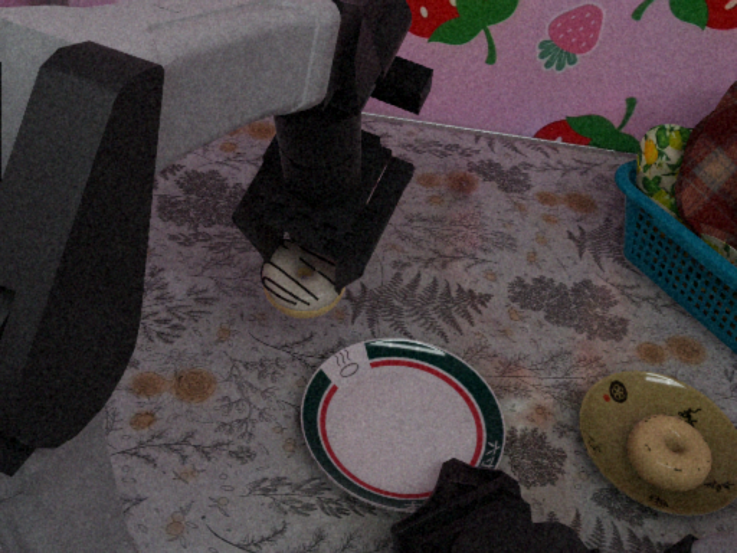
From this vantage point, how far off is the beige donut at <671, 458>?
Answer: ~673 mm
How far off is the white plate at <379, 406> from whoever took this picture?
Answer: ~720 mm
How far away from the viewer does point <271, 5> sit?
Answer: ~364 mm
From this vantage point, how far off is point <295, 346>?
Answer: ~766 mm
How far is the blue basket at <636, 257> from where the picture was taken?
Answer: ~889 mm
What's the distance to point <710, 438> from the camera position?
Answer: ~736 mm
